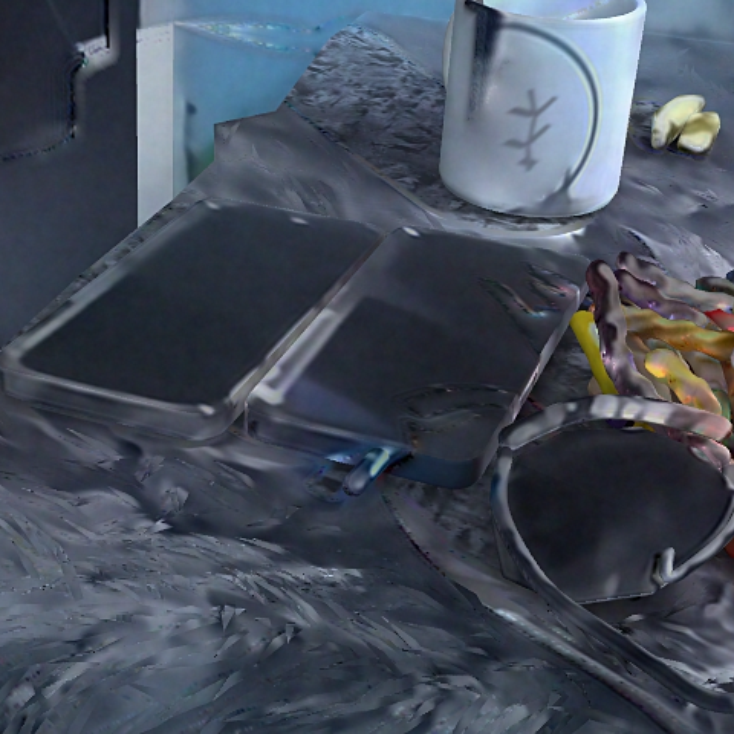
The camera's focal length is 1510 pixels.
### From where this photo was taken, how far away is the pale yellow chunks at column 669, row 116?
712 millimetres

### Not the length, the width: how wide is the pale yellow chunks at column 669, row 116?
32 millimetres

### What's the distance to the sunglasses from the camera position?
403 millimetres

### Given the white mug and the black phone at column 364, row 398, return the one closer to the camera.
The black phone

